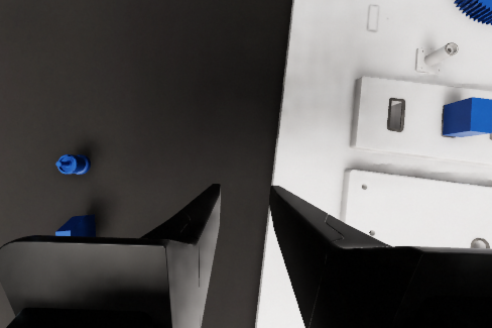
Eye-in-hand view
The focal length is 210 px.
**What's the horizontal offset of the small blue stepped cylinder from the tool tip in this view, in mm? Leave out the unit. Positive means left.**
+112

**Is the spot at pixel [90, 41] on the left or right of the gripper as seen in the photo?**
left

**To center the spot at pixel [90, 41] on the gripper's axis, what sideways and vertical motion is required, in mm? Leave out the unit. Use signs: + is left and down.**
+116, -83

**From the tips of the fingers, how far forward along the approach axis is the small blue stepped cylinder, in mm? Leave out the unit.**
39

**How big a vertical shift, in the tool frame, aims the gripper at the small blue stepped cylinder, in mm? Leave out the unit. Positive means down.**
-1

